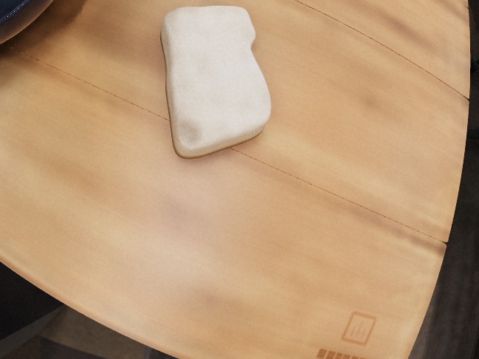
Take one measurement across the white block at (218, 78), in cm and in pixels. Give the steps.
Actual size ≈ 6.7 cm
Opposite edges: (165, 86), (261, 73)
Size in the image = √((261 - 165)² + (86 - 73)²) = 97 px
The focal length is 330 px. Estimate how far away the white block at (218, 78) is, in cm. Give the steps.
Depth = focal length × actual size / size in the image = 330 × 6.7 / 97 = 22.8 cm
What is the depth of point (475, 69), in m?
0.889
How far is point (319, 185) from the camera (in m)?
0.230
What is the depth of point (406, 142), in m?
0.250
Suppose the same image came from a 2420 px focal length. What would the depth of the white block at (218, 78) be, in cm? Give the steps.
Depth = focal length × actual size / size in the image = 2420 × 6.7 / 97 = 167.2 cm
